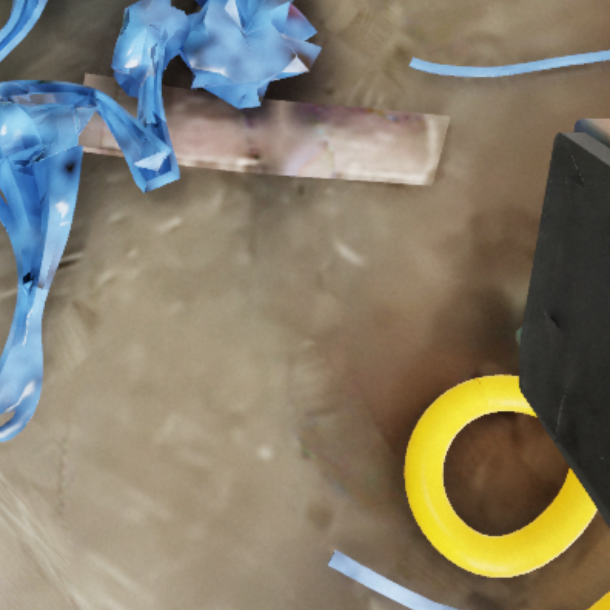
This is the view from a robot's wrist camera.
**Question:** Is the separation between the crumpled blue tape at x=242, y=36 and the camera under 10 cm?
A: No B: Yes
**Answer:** A

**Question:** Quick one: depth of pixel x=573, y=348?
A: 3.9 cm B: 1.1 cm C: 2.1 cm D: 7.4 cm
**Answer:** D

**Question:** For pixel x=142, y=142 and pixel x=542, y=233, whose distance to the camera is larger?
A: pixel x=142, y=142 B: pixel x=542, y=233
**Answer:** A

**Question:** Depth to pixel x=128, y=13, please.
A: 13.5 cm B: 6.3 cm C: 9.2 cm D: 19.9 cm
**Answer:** D

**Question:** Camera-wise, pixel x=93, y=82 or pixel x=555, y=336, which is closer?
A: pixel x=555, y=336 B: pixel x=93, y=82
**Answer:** A

